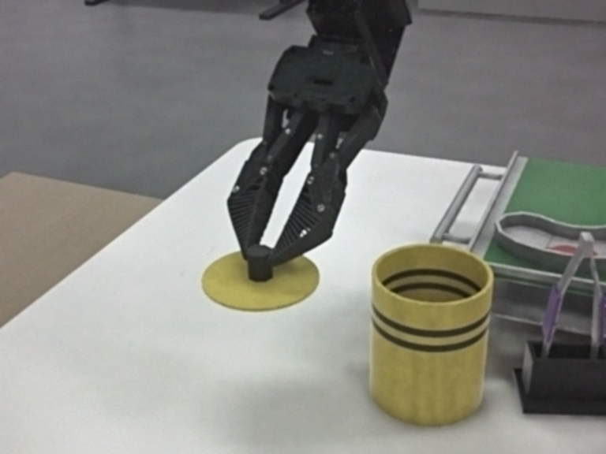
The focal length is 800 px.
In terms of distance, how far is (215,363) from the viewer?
0.643 meters

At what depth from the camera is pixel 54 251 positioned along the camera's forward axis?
7.916 feet

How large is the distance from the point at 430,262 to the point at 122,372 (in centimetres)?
25.8

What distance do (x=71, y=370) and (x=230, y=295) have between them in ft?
0.540

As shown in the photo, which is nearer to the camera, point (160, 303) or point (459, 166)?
point (160, 303)

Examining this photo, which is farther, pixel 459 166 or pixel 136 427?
pixel 459 166

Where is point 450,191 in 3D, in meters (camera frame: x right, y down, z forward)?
(0.170, -0.040, 0.917)

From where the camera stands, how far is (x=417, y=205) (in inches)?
34.99

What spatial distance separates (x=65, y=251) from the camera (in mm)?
2407

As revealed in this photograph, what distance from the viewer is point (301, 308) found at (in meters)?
0.711

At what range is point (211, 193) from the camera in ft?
3.055

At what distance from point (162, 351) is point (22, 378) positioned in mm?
110

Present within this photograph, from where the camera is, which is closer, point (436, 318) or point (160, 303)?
point (436, 318)

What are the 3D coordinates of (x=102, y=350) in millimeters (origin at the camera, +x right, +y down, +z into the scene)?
(-167, 102, 663)

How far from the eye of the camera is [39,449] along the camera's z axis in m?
0.560

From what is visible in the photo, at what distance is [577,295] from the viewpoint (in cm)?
66.9

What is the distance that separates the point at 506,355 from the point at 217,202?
1.300 feet
